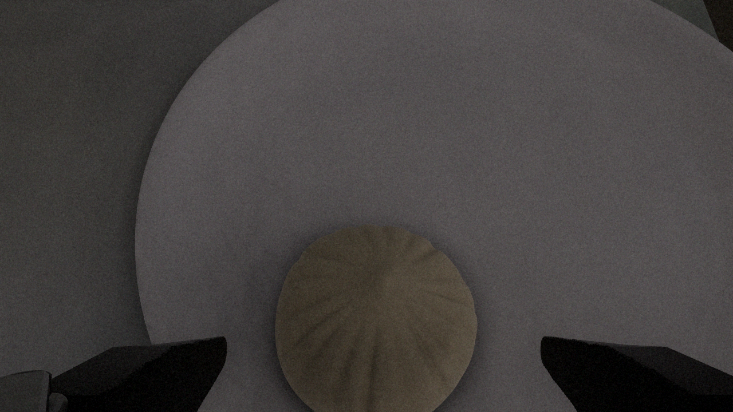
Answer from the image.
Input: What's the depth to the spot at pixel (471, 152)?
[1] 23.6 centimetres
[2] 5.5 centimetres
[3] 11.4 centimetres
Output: 1
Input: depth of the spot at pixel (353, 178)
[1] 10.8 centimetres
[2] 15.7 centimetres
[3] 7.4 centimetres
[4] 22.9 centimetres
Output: 4
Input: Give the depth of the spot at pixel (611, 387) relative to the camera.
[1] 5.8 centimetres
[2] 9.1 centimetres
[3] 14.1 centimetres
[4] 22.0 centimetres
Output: 2
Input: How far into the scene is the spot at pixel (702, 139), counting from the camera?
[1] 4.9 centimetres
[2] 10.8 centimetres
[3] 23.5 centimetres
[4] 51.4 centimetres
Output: 3
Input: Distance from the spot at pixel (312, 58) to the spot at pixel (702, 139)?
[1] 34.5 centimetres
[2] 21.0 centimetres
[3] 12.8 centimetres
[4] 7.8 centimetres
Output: 2
